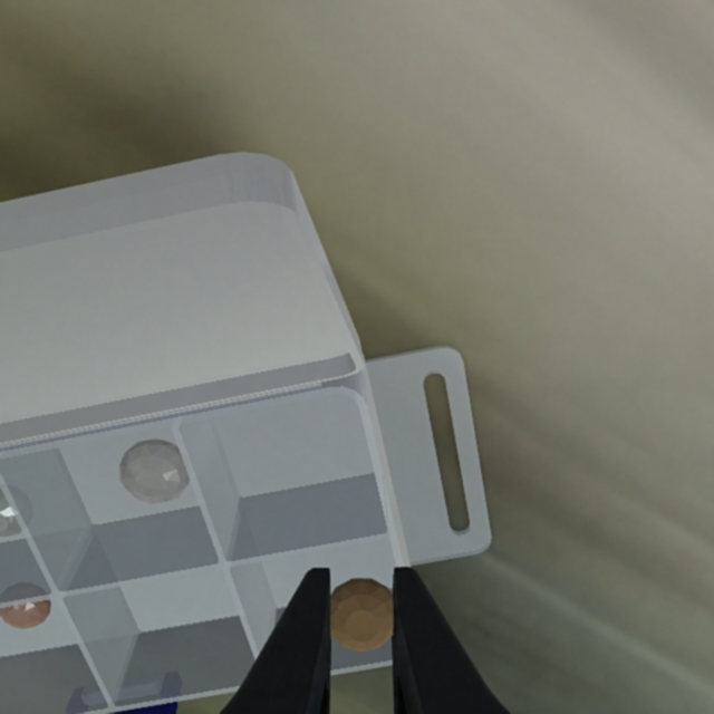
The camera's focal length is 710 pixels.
(1) How far from the brown gemstone @ (356,619) is the pinkish-grey gemstone @ (155,484)? A rough figure will do. Tell me briefly.
Solution: ~2 inches
(2) Length of the straight line joining pixel (481,298) and pixel (596,205)? A rough figure will do. Tell me briefly.
Solution: Roughly 1 inch.
(3) What's the camera depth reading for the pinkish-grey gemstone @ (155,484)? A rough figure will do. Tell me briefly.
Solution: Approximately 5 inches.
